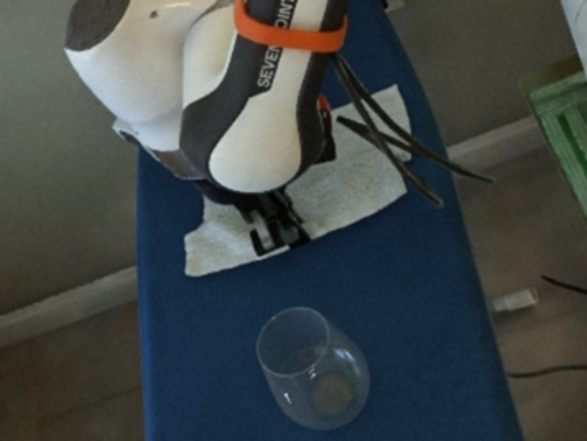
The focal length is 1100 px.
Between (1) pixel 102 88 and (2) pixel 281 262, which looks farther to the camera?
(2) pixel 281 262

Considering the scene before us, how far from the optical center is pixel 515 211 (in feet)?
6.94

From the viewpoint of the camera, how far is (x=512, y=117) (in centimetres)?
209.0

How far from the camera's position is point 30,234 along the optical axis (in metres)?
2.13

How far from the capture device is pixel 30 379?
92.69 inches

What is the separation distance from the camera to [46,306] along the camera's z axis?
2.33 m

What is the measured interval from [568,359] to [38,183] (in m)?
0.99

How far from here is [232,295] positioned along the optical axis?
1135mm

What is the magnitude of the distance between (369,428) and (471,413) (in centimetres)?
9.2

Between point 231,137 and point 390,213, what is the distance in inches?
16.68

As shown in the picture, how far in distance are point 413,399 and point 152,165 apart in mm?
430

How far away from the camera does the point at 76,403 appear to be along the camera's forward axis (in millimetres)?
2277

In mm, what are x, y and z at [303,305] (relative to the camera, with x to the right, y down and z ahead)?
(9, 83, 1101)

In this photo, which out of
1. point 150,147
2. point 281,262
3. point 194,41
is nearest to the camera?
point 194,41

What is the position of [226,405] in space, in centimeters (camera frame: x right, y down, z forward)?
(-6.5, 17.8, 107.3)

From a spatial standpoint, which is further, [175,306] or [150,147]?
[175,306]

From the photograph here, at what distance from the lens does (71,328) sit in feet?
7.81

